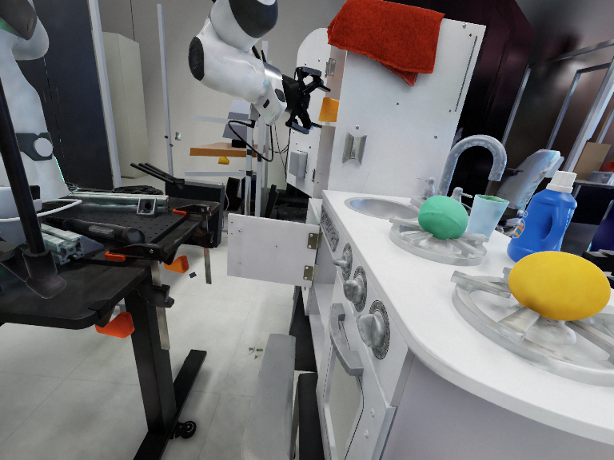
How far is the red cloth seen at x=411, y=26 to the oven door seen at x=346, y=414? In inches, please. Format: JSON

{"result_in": 27.8}

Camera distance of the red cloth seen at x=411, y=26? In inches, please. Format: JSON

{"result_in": 21.6}

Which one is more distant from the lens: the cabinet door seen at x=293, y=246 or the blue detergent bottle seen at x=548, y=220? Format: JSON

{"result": "cabinet door"}

